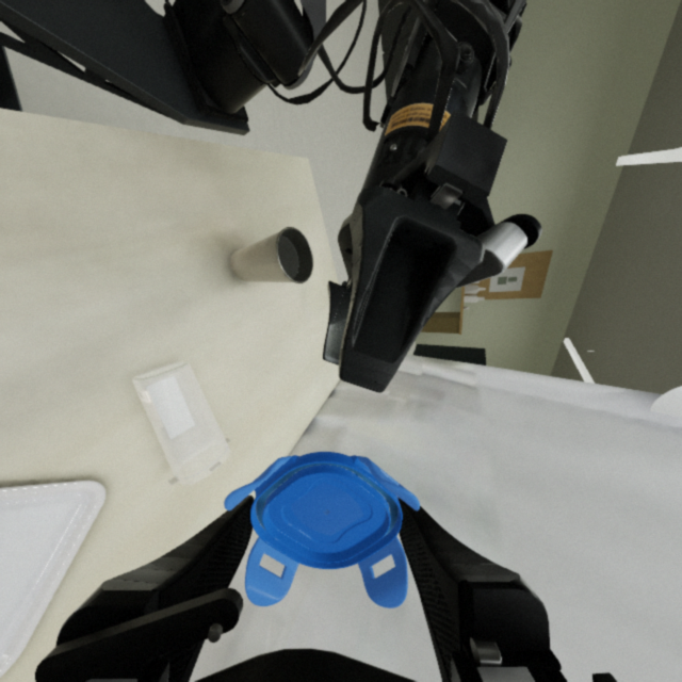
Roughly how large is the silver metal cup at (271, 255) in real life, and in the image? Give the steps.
Physical span ≈ 15.4 cm
Edges: (232, 255), (313, 255)
Apparent span = 313 − 232 = 81 px
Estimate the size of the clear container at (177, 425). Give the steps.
Physical span ≈ 17.7 cm
Edges: (165, 365), (205, 477)
Apparent span = √((205 − 165)² + (477 − 365)²) = 119 px
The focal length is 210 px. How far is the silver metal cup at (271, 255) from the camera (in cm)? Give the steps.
Depth = focal length × physical span / apparent span = 210 × 15.4 / 81 = 39.9 cm
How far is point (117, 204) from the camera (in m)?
0.270
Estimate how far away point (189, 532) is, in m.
0.368
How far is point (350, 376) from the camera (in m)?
0.089
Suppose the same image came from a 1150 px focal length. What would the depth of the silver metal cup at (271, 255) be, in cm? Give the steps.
Depth = focal length × physical span / apparent span = 1150 × 15.4 / 81 = 218.6 cm
